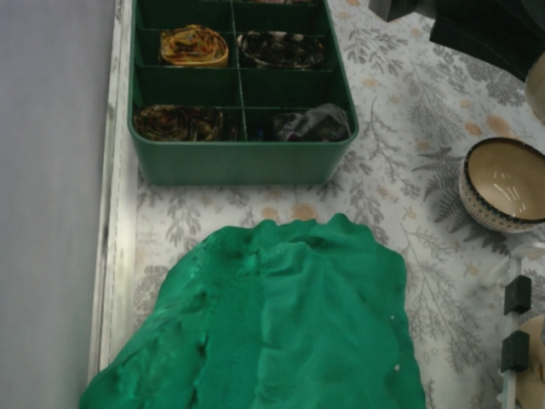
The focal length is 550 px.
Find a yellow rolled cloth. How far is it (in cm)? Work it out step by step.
Location: (207, 49)
Opposite edges: (160, 45), (227, 47)
Size in the image = sqrt((227 - 160)^2 + (47 - 45)^2) = 67 px
Real size: about 7.5 cm
Depth = focal length * real size / size in the image = 550 * 7.5 / 67 = 61.6 cm
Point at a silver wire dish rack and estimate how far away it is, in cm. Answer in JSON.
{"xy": [519, 344], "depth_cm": 45.5}
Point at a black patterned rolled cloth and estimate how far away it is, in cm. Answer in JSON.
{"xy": [282, 55], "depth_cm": 64.5}
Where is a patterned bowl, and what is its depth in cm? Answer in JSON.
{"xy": [506, 198], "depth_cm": 64.4}
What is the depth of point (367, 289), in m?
0.508
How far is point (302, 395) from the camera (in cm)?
41.1
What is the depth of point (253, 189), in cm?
61.1
